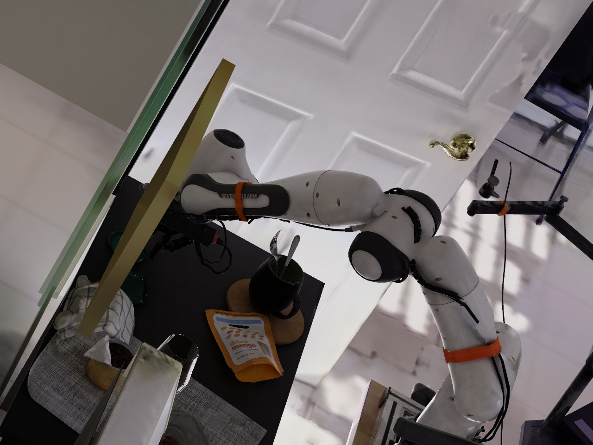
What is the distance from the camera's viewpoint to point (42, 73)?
19.413 ft

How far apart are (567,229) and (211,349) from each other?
32.61 inches

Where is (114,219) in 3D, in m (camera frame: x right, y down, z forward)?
(-0.389, -0.005, 4.426)

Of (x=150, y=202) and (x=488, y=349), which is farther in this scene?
(x=488, y=349)

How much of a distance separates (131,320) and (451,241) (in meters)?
0.70

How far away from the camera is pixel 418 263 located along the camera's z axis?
3.90 meters

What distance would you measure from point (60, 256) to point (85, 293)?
3.638 ft

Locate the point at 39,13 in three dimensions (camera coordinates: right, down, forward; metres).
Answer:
(-0.722, -0.587, 5.810)

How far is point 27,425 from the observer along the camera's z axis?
386.2 cm

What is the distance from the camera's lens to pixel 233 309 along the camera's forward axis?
4380mm

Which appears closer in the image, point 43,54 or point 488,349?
point 488,349

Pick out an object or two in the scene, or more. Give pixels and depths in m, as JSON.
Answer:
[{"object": "orange snack pouch", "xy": [236, 331], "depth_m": 4.312}]

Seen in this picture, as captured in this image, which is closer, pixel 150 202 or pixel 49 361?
pixel 150 202

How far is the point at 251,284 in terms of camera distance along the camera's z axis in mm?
4393

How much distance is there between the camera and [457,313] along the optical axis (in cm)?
392.0

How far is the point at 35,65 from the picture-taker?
5.91m

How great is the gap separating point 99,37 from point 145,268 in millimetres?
1599

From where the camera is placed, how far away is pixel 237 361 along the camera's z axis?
13.888 ft
